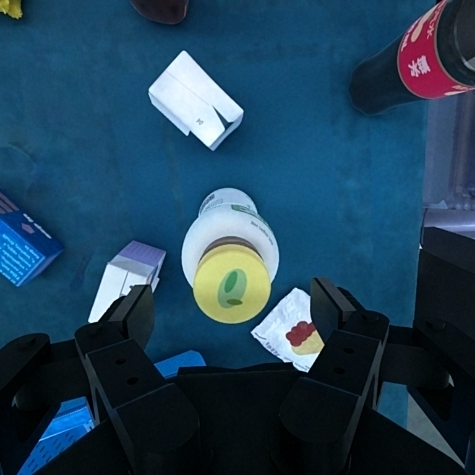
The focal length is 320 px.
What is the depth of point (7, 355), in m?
0.09
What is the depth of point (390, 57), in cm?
25.7
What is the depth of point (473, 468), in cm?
6.7
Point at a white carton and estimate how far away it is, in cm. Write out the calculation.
Position in the image: (190, 85)
Opposite edges: (163, 71), (227, 135)
Size in the image = √((227 - 163)² + (135 - 71)²) = 91 px
Actual size ≈ 7.2 cm
Depth = focal length × actual size / size in the image = 320 × 7.2 / 91 = 25.3 cm
